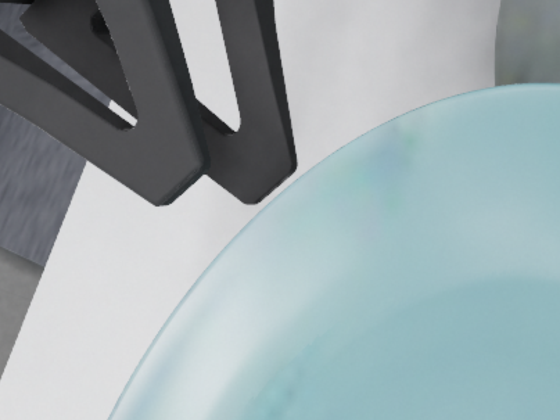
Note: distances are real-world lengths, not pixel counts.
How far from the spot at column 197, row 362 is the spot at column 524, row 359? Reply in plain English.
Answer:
It comes to 3.1 in.
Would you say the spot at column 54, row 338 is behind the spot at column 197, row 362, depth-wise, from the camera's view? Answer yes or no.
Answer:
yes
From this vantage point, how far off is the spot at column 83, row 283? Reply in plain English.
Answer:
21.8 in.
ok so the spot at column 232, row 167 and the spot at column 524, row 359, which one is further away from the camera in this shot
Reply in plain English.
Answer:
The more distant is the spot at column 232, row 167.
